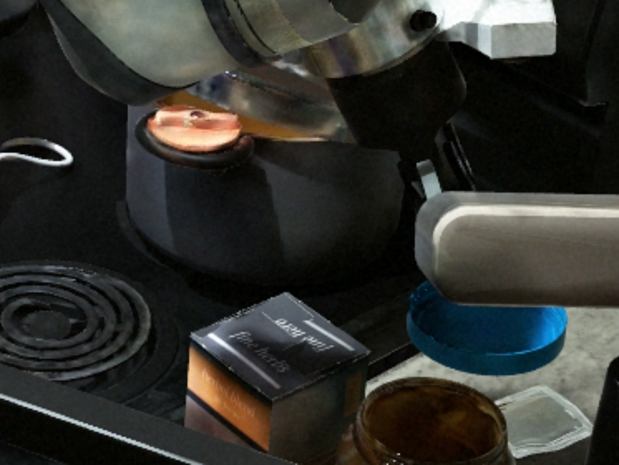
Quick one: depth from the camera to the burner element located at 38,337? Roughly 1.42 m.
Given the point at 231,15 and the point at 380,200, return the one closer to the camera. The point at 231,15 is nearer.
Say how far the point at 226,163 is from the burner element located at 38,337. Straight line: 0.19 m.
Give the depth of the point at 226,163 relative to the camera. 1.38 m.
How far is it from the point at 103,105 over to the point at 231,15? About 0.74 m.
